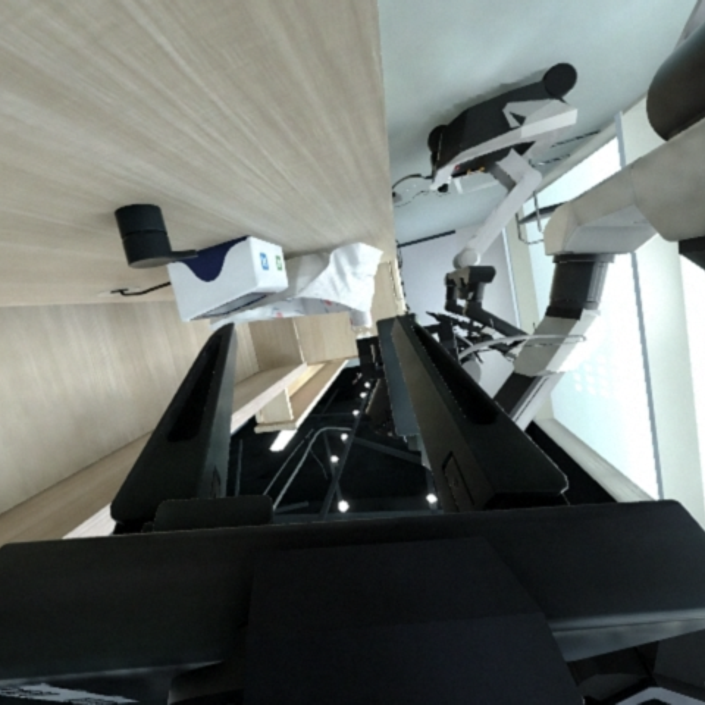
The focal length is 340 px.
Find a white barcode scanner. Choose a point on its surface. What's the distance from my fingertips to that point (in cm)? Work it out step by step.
Where the fingertips would meet: pixel (316, 331), depth ≈ 12.4 cm
White barcode scanner: pixel (232, 278), depth ≈ 36.6 cm
Ahead = object depth − fingertip depth = 36.6 − 12.4 = 24.2 cm
Right of the fingertips ≈ -8.5 cm
Down from the fingertips ≈ -7.2 cm
Total distance = √(ahead² + right² + down²) = √(24.2² + (-8.5)² + (-7.2)²) = 26.6 cm
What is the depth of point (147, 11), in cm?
9.7
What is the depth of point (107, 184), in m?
0.189
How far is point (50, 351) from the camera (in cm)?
48.1
